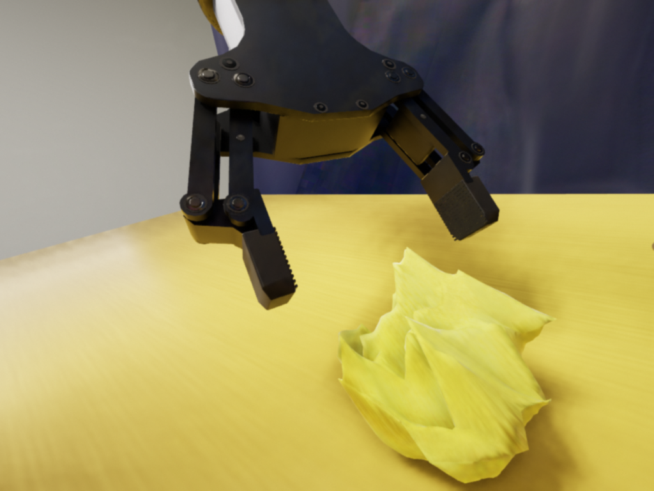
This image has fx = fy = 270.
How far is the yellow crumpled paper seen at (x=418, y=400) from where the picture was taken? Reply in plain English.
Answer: Somewhere near 70 mm.
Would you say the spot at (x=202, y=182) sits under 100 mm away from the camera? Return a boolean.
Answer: true
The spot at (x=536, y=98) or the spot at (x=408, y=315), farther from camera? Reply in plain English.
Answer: My answer is the spot at (x=536, y=98).
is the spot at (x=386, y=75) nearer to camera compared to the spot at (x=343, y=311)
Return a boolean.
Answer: true
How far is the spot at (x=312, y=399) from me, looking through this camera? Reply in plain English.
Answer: It's about 102 mm away.
